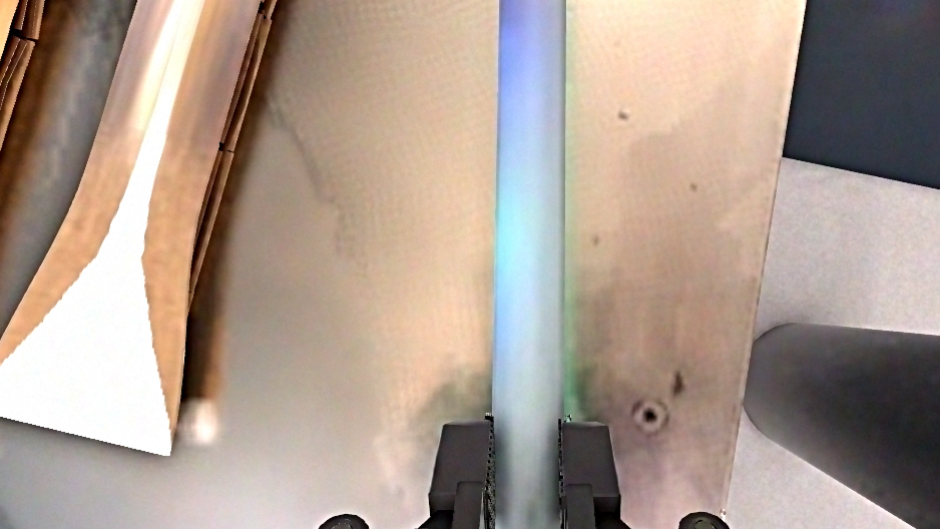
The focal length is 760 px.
For this image, determine the depth of the long brown strip at (177,52). Answer in a sentence. In camera coordinates, the long brown strip at (177,52) has a depth of 20.3 centimeters.
Compute the x-y correction (gripper frame, no approach) needed to point the gripper at the long brown strip at (177,52). Answer in a sentence. Centering the claw on the long brown strip at (177,52) means moving it 9.4 centimeters left and 5.0 centimeters up.
